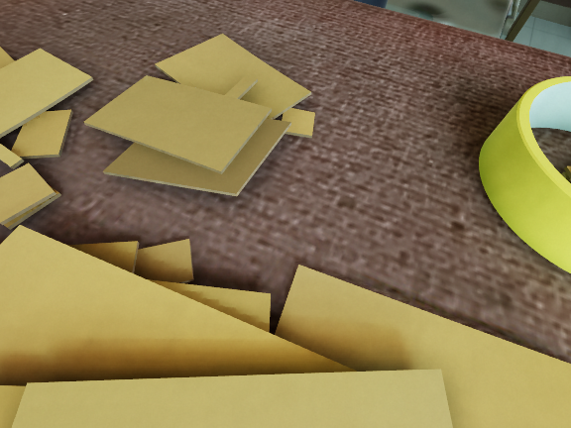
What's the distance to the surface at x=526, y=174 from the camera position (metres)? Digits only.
0.102
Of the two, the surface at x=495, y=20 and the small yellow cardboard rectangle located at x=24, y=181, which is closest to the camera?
small yellow cardboard rectangle located at x=24, y=181
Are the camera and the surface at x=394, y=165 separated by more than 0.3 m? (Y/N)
N
